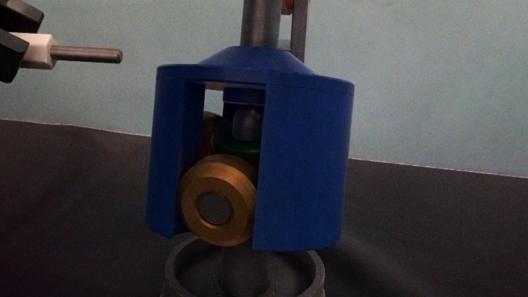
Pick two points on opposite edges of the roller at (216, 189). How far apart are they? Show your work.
Real size ≈ 2.5 cm
Edges: (212, 243), (219, 154)
Size in pixels = √((219 − 212)² + (243 − 154)²) = 89 px
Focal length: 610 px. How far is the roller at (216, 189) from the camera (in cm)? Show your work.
Depth = focal length × real size ÷ size in pixels = 610 × 2.5 ÷ 89 = 17.1 cm
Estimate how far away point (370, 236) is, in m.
0.42
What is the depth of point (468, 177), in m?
0.53
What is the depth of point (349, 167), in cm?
54.1
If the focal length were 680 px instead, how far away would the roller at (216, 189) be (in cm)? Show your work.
Depth = focal length × real size ÷ size in pixels = 680 × 2.5 ÷ 89 = 19.1 cm
